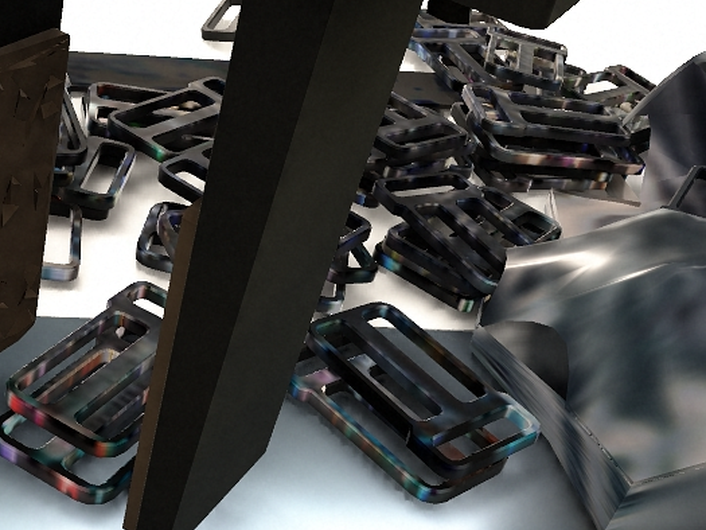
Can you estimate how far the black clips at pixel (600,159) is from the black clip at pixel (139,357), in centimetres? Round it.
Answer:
Roughly 12 centimetres.
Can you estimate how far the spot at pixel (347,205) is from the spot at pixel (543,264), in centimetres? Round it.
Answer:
Roughly 7 centimetres.
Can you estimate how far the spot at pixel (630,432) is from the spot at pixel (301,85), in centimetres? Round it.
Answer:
Roughly 9 centimetres.
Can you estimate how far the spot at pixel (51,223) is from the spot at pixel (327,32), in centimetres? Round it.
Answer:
Roughly 11 centimetres.
